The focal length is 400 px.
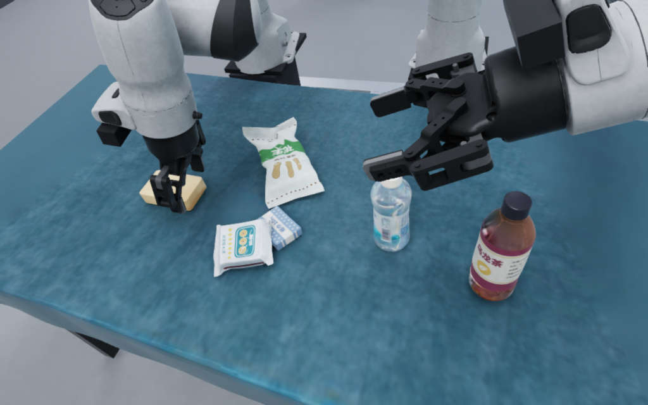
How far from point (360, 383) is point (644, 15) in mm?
482

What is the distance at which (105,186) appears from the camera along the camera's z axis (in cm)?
86.9

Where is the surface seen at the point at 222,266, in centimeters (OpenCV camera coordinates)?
(-16.9, 10.7, 67.1)

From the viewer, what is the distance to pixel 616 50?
0.26 m

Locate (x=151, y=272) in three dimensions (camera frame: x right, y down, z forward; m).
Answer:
(-0.300, 0.122, 0.704)

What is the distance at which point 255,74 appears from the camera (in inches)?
42.83

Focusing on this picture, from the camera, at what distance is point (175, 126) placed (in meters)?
0.53

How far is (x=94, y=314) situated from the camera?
0.66 metres

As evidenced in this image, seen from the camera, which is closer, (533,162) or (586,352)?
(586,352)

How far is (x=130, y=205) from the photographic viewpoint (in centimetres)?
82.0

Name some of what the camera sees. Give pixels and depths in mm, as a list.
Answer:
- clear water bottle [386,204]: 572 mm
- brown tea bottle [501,235]: 485 mm
- small white snack packet [245,250]: 670 mm
- white snack bag [287,159]: 775 mm

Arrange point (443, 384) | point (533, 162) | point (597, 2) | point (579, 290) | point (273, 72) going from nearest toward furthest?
point (597, 2) → point (443, 384) → point (579, 290) → point (533, 162) → point (273, 72)

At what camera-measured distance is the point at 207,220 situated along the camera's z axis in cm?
76.5

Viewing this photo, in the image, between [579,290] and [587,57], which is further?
[579,290]

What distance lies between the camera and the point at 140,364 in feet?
4.48

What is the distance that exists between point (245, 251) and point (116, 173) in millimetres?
422

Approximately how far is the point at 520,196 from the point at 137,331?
584 millimetres

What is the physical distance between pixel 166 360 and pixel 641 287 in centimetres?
74.4
